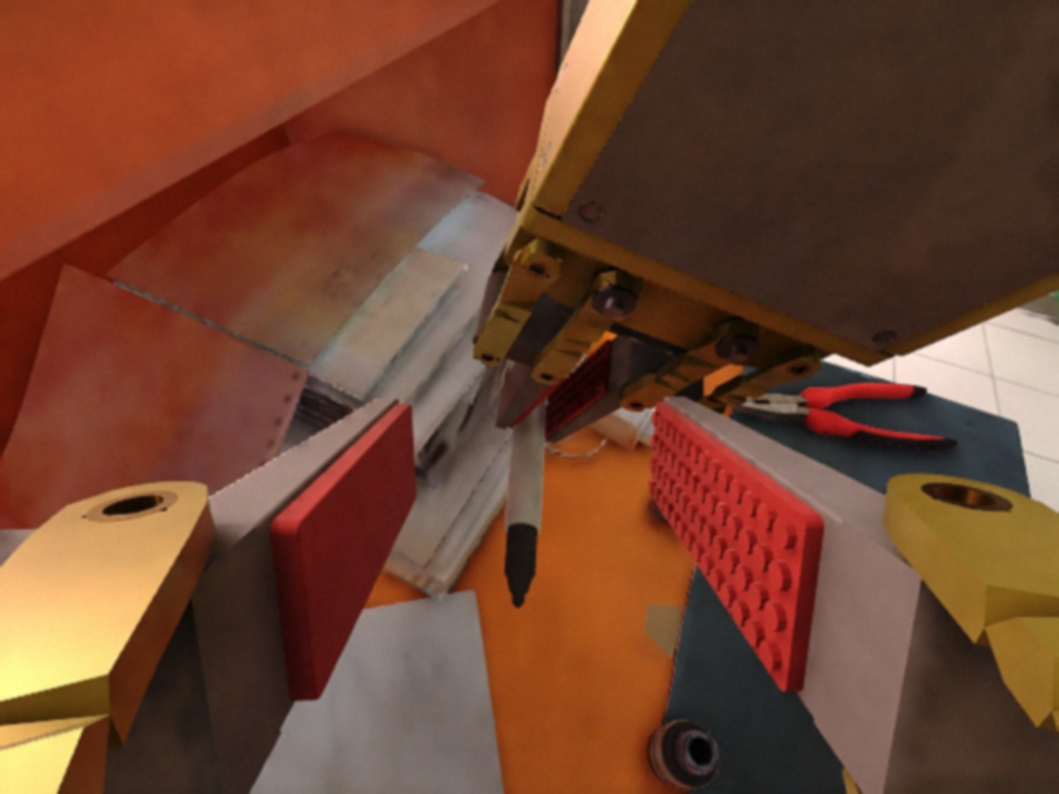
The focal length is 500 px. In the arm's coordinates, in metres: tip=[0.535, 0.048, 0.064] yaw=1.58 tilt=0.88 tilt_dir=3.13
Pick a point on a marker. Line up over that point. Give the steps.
Marker: at (523, 561)
Spot straight below the gripper: (523, 572)
Offset right in the image ≈ 0.000 m
Offset up in the image ≈ 0.004 m
Image right, in the arm's axes = (cos(yaw), sin(yaw)) = (cos(1.58), sin(1.58)) = (-0.009, 1.000)
Image up, in the arm's axes = (-sin(yaw), cos(yaw)) = (-1.000, -0.009)
Move = offset right × image right + offset up × image up = 0.000 × (-0.009, 1.000) + 0.004 × (-1.000, -0.009) = (-0.004, 0.000) m
New position = tip + move = (0.535, 0.048) + (-0.004, 0.000) = (0.531, 0.048) m
Distance to move = √((-0.004)² + 0.000²) = 0.004 m
Lined up before the move (within 0.02 m)? 0.004 < 0.02, so yes
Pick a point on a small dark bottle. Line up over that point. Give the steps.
Small dark bottle: at (695, 748)
Spot straight below the gripper: (523, 572)
Offset right in the image ≈ 0.081 m
Offset up in the image ≈ -0.044 m
Image right, in the arm's axes = (cos(yaw), sin(yaw)) = (cos(1.58), sin(1.58)) = (-0.009, 1.000)
Image up, in the arm's axes = (-sin(yaw), cos(yaw)) = (-1.000, -0.009)
Move = offset right × image right + offset up × image up = 0.081 × (-0.009, 1.000) + (-0.044) × (-1.000, -0.009) = (0.043, 0.081) m
New position = tip + move = (0.535, 0.048) + (0.043, 0.081) = (0.578, 0.129) m
Distance to move = √(0.043² + 0.081²) = 0.092 m
Lined up before the move (within 0.02 m)? 0.092 ≥ 0.02, so no
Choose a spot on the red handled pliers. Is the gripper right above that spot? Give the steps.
Red handled pliers: at (761, 409)
Spot straight below the gripper: (523, 572)
Offset right in the image ≈ 0.190 m
Offset up in the image ≈ 0.168 m
Image right, in the arm's axes = (cos(yaw), sin(yaw)) = (cos(1.58), sin(1.58)) = (-0.009, 1.000)
Image up, in the arm's axes = (-sin(yaw), cos(yaw)) = (-1.000, -0.009)
Move = offset right × image right + offset up × image up = 0.190 × (-0.009, 1.000) + 0.168 × (-1.000, -0.009) = (-0.170, 0.188) m
New position = tip + move = (0.535, 0.048) + (-0.170, 0.188) = (0.365, 0.236) m
Distance to move = √((-0.170)² + 0.188²) = 0.253 m
Lined up (within 0.02 m)? 0.253 ≥ 0.02, so no
